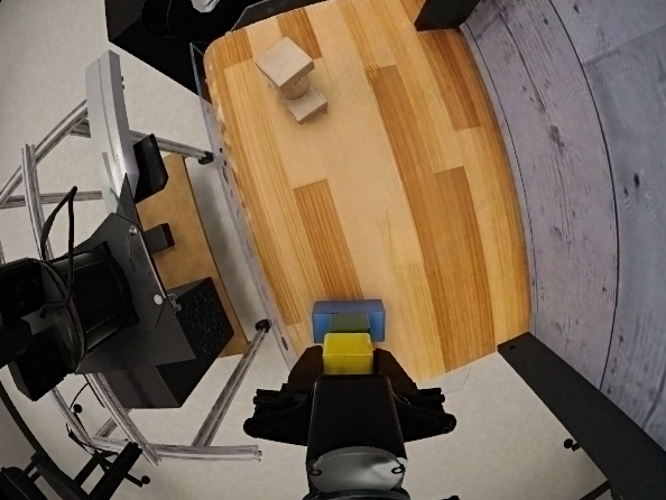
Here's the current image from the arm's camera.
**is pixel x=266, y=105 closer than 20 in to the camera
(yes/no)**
yes

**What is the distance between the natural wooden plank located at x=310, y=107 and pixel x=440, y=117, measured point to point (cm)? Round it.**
approximately 11 cm

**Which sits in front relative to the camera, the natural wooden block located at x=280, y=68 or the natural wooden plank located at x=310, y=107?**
the natural wooden block

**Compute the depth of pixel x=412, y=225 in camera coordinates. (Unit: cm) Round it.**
approximately 24 cm

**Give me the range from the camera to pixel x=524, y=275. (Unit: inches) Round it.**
approximately 10 in

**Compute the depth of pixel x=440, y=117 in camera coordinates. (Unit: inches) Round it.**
approximately 9 in

